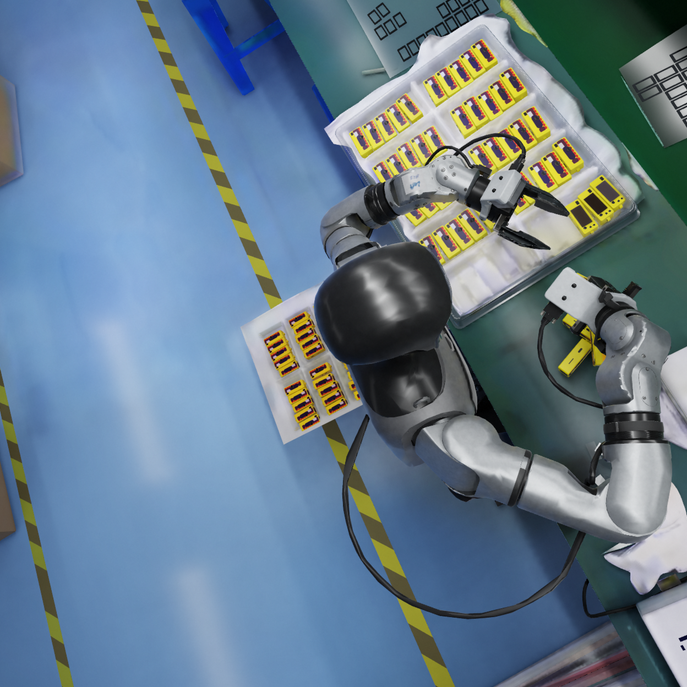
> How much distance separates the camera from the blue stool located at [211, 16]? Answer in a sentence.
The distance between the lens and the blue stool located at [211, 16] is 206.9 cm.
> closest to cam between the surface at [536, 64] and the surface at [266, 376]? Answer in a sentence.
When the surface at [536, 64] and the surface at [266, 376] are compared by distance to the camera, the closer is the surface at [536, 64].
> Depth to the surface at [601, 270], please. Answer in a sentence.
The z-distance from the camera to the surface at [601, 270] is 102.2 cm.
